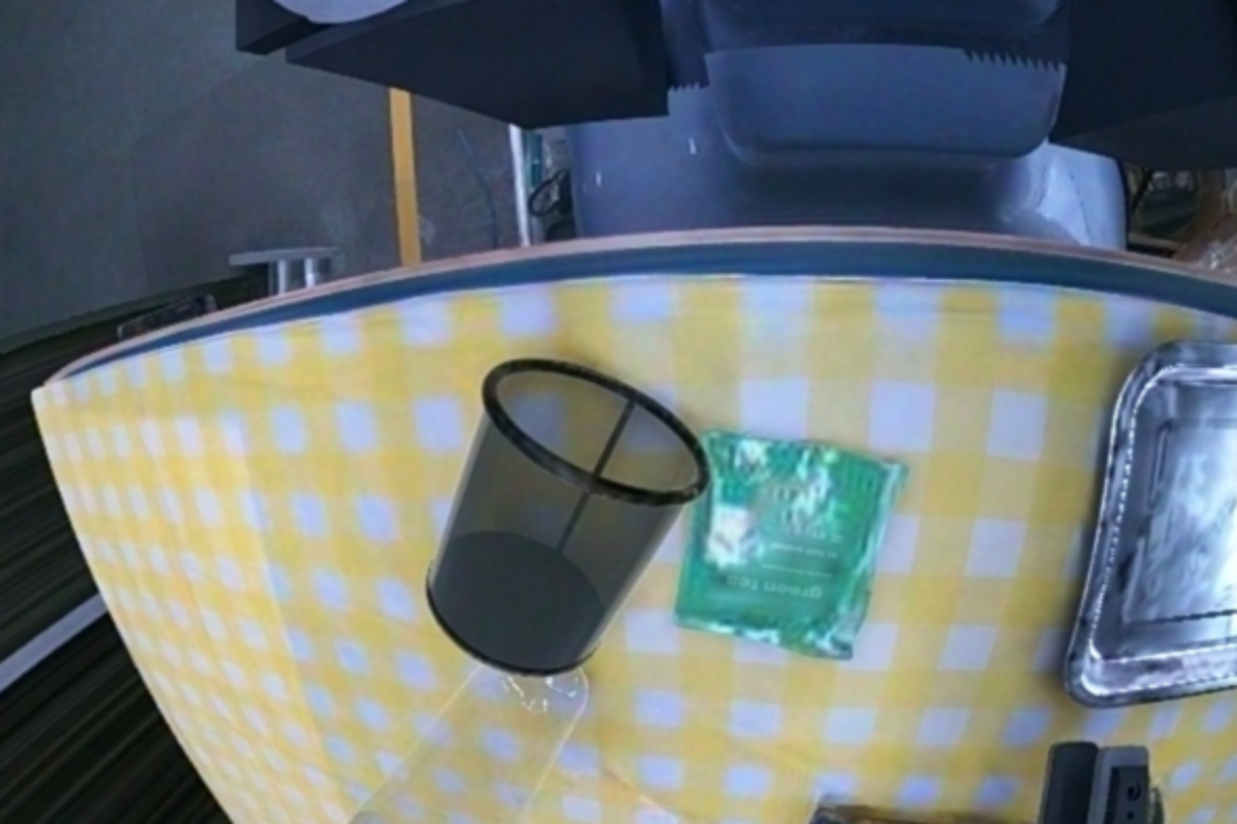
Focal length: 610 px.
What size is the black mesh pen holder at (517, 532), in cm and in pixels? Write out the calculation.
True size ~ 12.6 cm
Edge pixels: (453, 641), (629, 384)
Size in the image = sqrt((629 - 453)**2 + (641 - 384)**2) = 311 px
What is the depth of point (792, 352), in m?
0.226
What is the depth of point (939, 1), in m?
0.205
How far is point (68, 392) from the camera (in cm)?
39.7
